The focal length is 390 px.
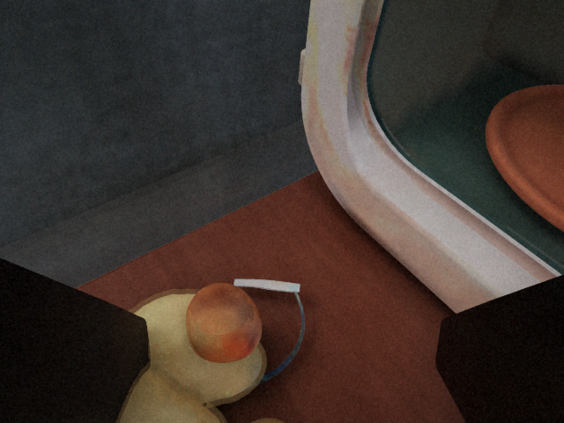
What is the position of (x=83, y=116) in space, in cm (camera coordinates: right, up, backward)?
(-6.9, 3.3, -13.4)

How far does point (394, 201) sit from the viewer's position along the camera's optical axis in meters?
0.114

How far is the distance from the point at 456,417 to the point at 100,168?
0.143 m

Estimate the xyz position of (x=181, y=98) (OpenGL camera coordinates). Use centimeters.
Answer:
(-4.0, 4.5, -15.4)

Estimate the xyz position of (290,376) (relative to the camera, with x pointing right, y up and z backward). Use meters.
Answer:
(0.002, -0.045, -0.105)

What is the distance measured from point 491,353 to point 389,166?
0.065m

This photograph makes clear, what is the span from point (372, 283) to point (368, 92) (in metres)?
0.067

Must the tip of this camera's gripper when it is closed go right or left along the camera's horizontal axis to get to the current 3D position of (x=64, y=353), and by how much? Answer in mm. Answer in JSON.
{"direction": "left", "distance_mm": 31}

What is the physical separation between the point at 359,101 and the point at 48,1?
94mm

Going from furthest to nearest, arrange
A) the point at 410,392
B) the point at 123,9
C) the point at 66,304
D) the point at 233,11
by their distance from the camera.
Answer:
the point at 233,11 → the point at 123,9 → the point at 410,392 → the point at 66,304

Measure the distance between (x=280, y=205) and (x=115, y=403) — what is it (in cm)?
9.1

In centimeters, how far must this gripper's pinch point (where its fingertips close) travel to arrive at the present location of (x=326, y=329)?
3.6

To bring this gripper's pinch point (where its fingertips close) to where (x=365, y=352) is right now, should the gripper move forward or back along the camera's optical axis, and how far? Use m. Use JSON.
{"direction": "forward", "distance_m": 0.030}

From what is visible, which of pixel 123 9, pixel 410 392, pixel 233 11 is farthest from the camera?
pixel 233 11

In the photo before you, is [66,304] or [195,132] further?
[195,132]

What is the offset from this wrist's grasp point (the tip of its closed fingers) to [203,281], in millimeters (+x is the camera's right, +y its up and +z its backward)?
(-27, 5, -42)

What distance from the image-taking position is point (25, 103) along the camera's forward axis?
0.121m

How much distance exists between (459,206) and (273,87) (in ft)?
0.357

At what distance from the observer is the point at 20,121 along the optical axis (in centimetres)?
12.3

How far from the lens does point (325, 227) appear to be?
13.8 cm

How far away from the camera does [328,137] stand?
122 mm

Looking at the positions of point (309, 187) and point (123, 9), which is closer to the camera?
point (123, 9)

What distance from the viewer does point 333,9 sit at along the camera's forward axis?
97mm

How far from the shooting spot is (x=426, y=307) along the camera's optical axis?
120 mm

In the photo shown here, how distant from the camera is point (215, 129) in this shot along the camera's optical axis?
172 mm

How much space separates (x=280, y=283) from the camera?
0.113 meters
